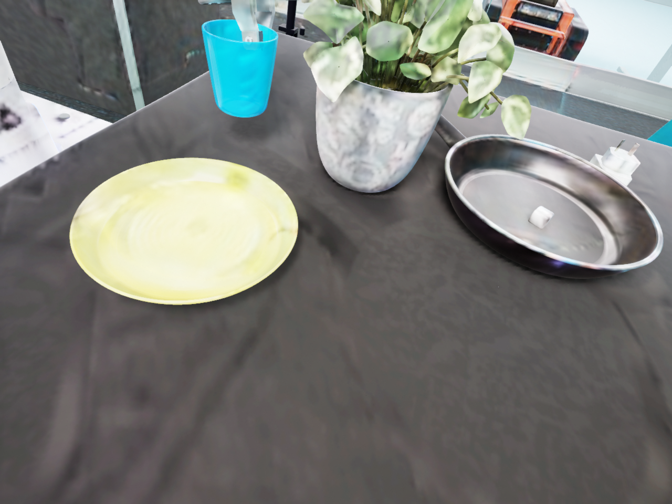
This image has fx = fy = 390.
The camera is separated from the small white die located at [542, 218] by 16.8 inches.
As the crow flies, the blue cup located at [231, 70] to the green plant located at [390, 85] is 6.4 inches.
Of the yellow plate located at [149, 238] and the blue cup located at [231, 70], the one farther from the camera is the blue cup.
